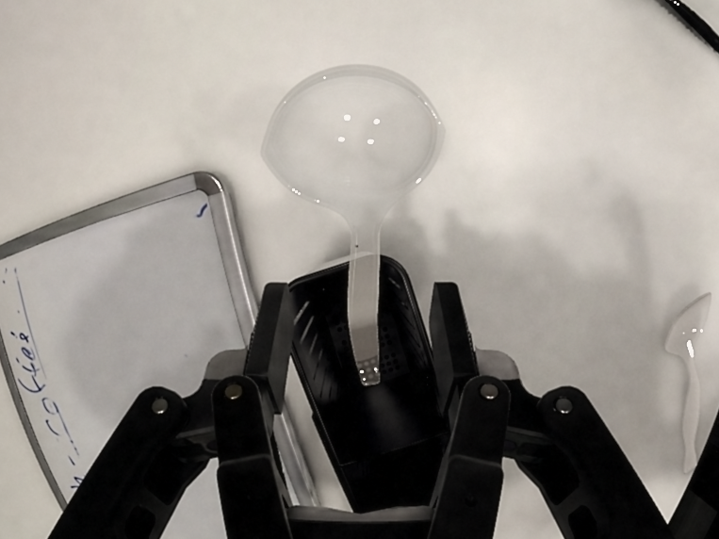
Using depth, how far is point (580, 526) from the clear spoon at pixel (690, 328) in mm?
330mm
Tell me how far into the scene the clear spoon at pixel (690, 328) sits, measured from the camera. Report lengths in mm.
298mm
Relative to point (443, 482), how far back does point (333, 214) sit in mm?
220mm
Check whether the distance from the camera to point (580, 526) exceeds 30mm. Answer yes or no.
Yes
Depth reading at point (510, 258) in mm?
297mm
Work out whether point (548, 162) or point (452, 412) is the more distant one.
Point (548, 162)
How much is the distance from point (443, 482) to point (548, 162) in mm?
280mm
